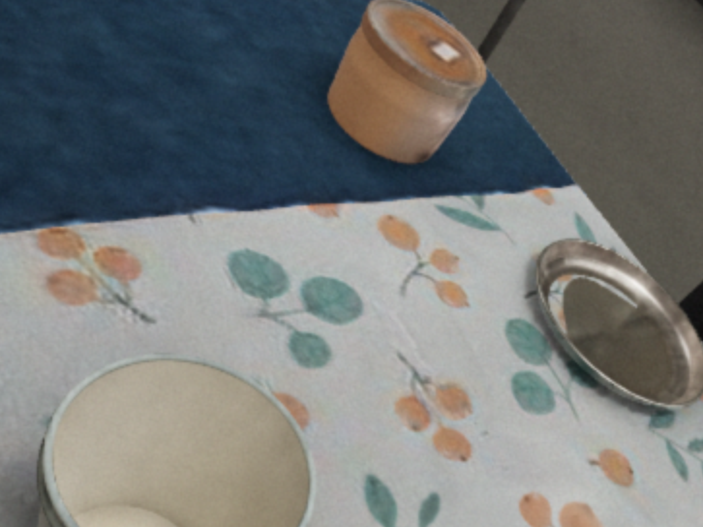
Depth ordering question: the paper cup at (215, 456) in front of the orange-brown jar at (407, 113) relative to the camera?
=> yes
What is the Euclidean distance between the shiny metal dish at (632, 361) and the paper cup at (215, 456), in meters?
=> 0.325
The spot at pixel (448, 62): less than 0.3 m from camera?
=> no
